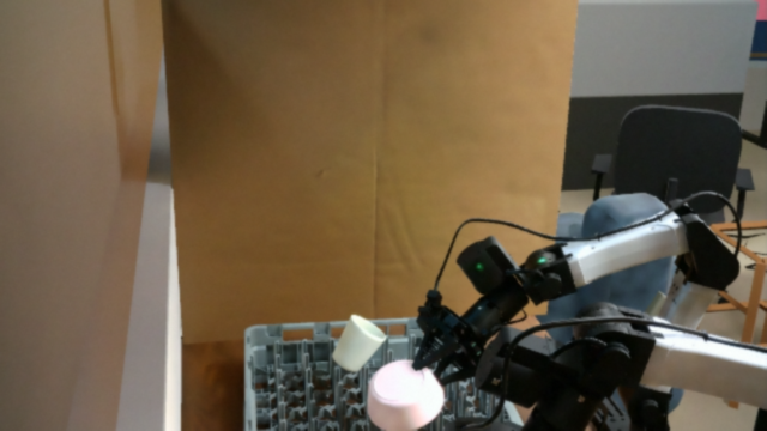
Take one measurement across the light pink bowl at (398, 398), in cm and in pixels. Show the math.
Real span ≈ 11.4 cm
Opposite edges: (368, 395), (443, 395)
Span in pixels = 443 - 368 = 75 px
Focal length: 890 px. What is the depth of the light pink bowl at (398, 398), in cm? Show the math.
Depth = focal length * real span / span in pixels = 890 * 11.4 / 75 = 135.3 cm
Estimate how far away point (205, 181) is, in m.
1.760
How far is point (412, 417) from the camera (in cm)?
131.5
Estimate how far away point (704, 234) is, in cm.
132.1
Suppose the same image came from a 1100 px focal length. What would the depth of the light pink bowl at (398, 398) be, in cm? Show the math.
Depth = focal length * real span / span in pixels = 1100 * 11.4 / 75 = 167.2 cm
